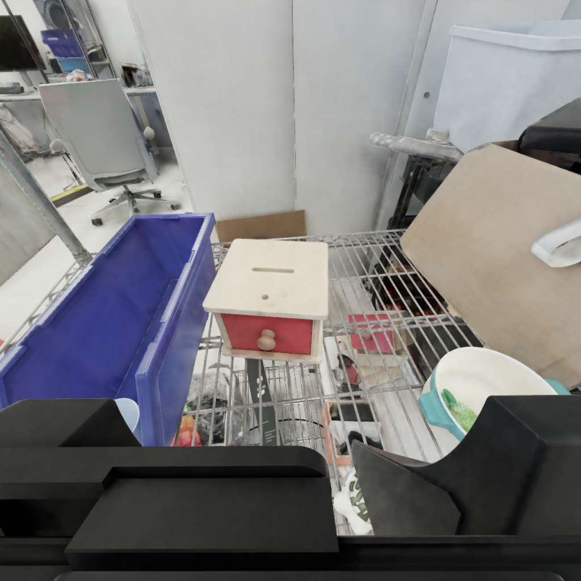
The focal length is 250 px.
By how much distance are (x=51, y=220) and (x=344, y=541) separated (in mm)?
672

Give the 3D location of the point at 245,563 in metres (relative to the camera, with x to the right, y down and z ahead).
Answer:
(-0.005, 0.029, 0.027)

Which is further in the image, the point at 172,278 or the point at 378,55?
the point at 378,55

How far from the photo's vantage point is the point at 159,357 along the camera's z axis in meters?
0.226

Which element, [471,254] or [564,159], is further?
[564,159]

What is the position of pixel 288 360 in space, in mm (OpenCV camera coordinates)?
(-3, 101, 360)

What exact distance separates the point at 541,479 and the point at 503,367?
0.349 m

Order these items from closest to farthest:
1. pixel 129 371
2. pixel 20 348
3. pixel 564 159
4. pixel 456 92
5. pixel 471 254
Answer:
pixel 20 348 → pixel 129 371 → pixel 471 254 → pixel 564 159 → pixel 456 92

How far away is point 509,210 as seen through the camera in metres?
0.378

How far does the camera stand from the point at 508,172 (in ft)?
1.265

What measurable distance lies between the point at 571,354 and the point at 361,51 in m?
1.049

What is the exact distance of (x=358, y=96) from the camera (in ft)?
3.052

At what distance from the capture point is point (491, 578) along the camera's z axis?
23mm

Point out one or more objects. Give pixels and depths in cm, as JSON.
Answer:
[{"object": "wooden box", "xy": [268, 281], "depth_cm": 32.5}, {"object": "white strap", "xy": [549, 244], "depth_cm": 29.0}]

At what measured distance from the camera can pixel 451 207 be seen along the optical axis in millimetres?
459

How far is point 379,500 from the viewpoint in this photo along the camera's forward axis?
0.328 feet

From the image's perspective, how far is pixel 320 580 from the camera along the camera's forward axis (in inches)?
0.90

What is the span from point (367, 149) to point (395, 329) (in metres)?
0.947
